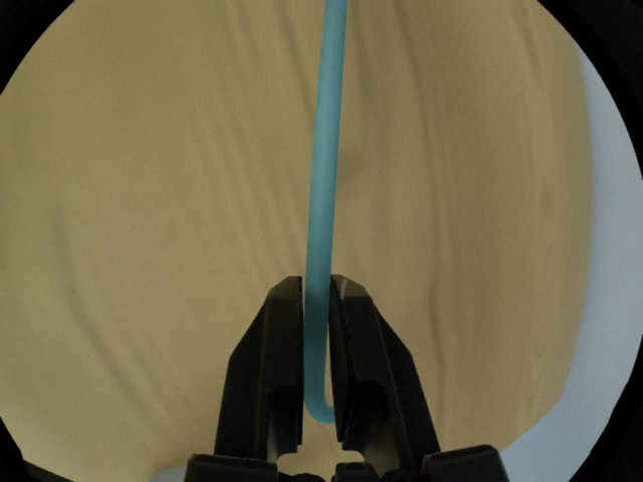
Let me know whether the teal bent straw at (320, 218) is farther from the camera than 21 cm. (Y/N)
N

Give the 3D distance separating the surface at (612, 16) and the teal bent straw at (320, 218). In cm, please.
8.4 cm

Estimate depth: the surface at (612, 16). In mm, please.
9 mm

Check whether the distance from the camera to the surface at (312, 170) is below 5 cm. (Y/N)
N

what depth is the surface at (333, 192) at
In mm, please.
92 mm

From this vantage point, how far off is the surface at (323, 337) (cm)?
9.6 cm

